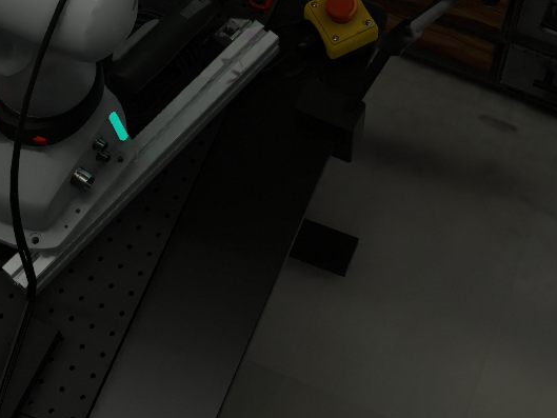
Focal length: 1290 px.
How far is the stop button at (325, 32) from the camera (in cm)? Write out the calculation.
Physical span ≈ 10.2 cm
Edges: (295, 46), (368, 12)
Span in pixels = √((368 − 295)² + (46 − 12)²) = 81 px
Distance from the camera = focal length × physical span / span in pixels = 1290 × 10.2 / 81 = 162.4 cm
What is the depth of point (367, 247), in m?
2.273
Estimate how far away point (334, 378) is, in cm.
215.5
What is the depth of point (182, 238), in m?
1.532
